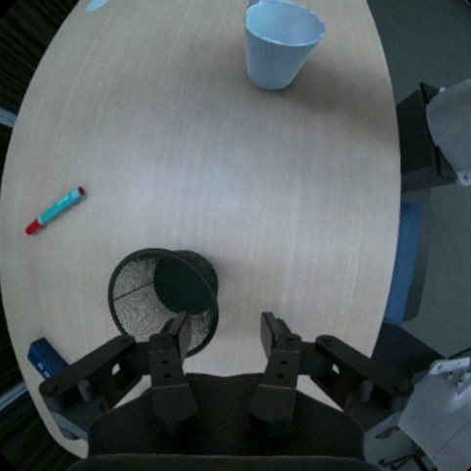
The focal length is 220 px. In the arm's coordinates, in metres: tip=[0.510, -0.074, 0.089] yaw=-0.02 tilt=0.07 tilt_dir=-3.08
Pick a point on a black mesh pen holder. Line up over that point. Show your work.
Black mesh pen holder: at (181, 289)
Going straight down, the gripper lands at: (233, 285)
Offset right in the image: about -0.062 m
Offset up in the image: about -0.007 m
Image right, in the arm's axes = (cos(yaw), sin(yaw)) = (cos(-0.02), sin(-0.02)) = (1.000, -0.020)
Image up, in the arm's axes = (-sin(yaw), cos(yaw)) = (0.020, 1.000)
Move = offset right * image right + offset up * image up = -0.062 * (1.000, -0.020) + (-0.007) * (0.020, 1.000) = (-0.062, -0.006) m
New position = tip + move = (0.510, -0.074) + (-0.062, -0.006) = (0.448, -0.080) m
Distance to move = sqrt((-0.062)^2 + (-0.006)^2) = 0.062 m
Lined up before moving (within 0.02 m)? 0.062 >= 0.02, so no
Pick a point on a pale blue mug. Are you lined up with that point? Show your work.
Pale blue mug: at (277, 55)
Going straight down, the gripper lands at: (233, 285)
Offset right in the image: about 0.042 m
Offset up in the image: about 0.232 m
Image right, in the arm's axes = (cos(yaw), sin(yaw)) = (cos(-0.02), sin(-0.02)) = (1.000, -0.020)
Image up, in the arm's axes = (-sin(yaw), cos(yaw)) = (0.020, 1.000)
Move = offset right * image right + offset up * image up = 0.042 * (1.000, -0.020) + 0.232 * (0.020, 1.000) = (0.047, 0.231) m
New position = tip + move = (0.510, -0.074) + (0.047, 0.231) = (0.557, 0.157) m
Distance to move = sqrt(0.047^2 + 0.231^2) = 0.236 m
Lined up (within 0.02 m)? 0.236 >= 0.02, so no
